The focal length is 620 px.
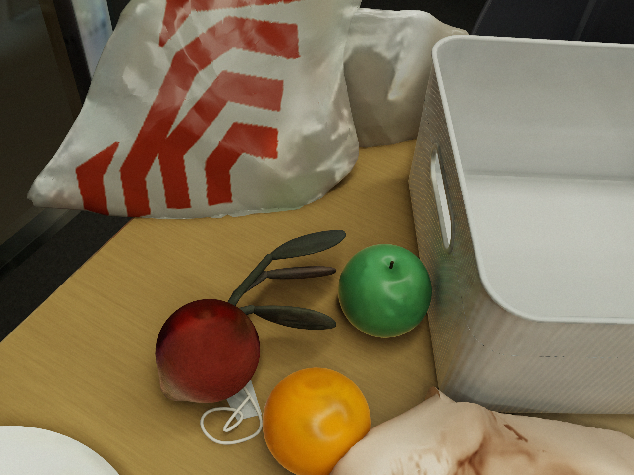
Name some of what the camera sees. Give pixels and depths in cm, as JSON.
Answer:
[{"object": "green round fruit", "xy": [396, 276], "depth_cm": 49.0}]

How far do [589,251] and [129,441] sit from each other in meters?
0.46

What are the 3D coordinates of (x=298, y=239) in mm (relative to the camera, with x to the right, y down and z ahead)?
(-16, 1, 534)

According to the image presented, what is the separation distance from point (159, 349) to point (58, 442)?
0.310 feet

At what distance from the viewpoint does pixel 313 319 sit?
491mm

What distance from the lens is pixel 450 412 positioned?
439 millimetres

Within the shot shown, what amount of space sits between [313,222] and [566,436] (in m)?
0.29

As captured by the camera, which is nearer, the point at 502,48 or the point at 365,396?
the point at 365,396

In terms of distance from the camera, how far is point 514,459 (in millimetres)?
432

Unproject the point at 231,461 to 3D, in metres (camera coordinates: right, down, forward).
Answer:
(-0.064, 0.168, 0.465)

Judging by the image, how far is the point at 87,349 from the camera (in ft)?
1.69

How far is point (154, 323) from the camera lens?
0.53 metres

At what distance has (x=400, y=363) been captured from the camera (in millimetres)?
527

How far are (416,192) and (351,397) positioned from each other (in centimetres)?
24.5

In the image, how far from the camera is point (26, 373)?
0.50 m

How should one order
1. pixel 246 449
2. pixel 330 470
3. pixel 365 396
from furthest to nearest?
pixel 365 396 > pixel 246 449 > pixel 330 470

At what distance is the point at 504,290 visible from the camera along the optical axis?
0.58 metres
